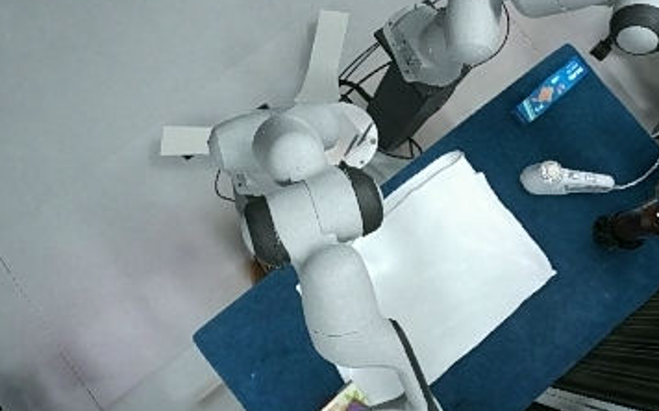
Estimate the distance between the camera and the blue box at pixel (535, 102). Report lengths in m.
It's 1.78 m away.

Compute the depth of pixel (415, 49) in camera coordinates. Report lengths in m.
Around 1.71 m.

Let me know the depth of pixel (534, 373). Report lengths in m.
About 1.73 m from the camera.

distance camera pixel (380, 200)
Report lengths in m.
Maybe 1.09 m.

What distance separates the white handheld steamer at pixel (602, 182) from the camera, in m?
About 1.72 m.

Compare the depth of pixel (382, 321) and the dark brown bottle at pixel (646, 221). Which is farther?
That's the dark brown bottle at pixel (646, 221).

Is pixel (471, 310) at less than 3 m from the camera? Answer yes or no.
yes

